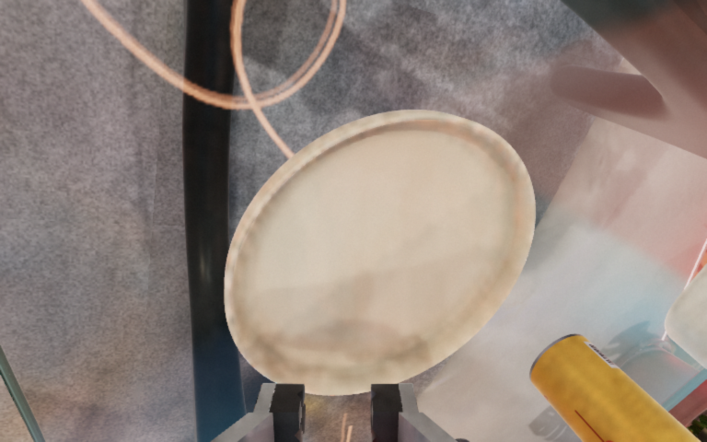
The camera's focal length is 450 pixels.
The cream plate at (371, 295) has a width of 196 millimetres.
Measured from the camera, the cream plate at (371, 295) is 292 millimetres away.
